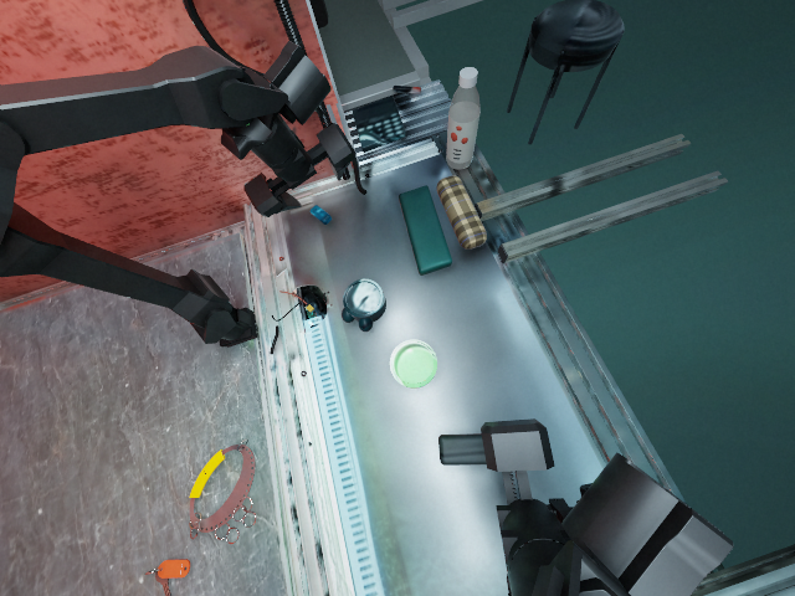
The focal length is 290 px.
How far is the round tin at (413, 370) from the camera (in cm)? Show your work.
Real size: about 8.4 cm
Endpoints: (413, 339), (413, 388)
Size in pixels = 388 - 339 = 49 px
Distance from the camera = focal length * real size / size in pixels = 290 * 8.4 / 49 = 49.7 cm
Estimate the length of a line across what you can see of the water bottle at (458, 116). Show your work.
Real size: about 5.7 cm
Endpoints: (448, 115), (478, 120)
Size in pixels = sqrt((478 - 448)^2 + (120 - 115)^2) = 30 px
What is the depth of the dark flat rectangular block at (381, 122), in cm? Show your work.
Real size: about 11.3 cm
Endpoints: (358, 131), (399, 116)
Size in pixels = sqrt((399 - 358)^2 + (131 - 116)^2) = 44 px
Distance from the camera = focal length * real size / size in pixels = 290 * 11.3 / 44 = 74.5 cm
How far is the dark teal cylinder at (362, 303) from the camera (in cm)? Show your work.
Real size: about 8.2 cm
Endpoints: (344, 293), (382, 314)
Size in pixels = sqrt((382 - 344)^2 + (314 - 293)^2) = 43 px
Distance from the camera = focal length * real size / size in pixels = 290 * 8.2 / 43 = 55.3 cm
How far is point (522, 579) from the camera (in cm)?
18.8
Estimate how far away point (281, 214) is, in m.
0.686
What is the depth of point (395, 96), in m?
0.789
